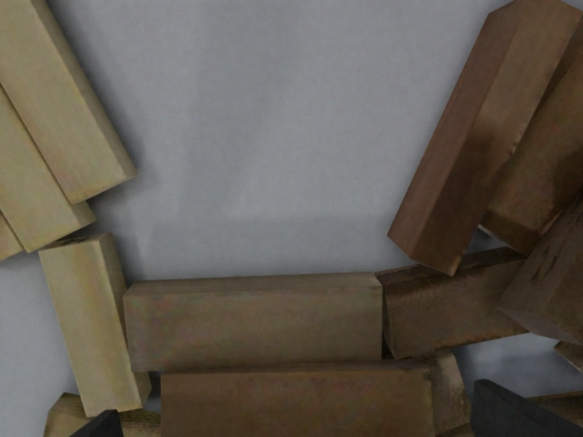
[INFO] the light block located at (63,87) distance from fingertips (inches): 3.9
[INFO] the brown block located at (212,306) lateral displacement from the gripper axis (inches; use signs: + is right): -0.9
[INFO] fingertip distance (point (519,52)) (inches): 4.0
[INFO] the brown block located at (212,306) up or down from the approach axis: up
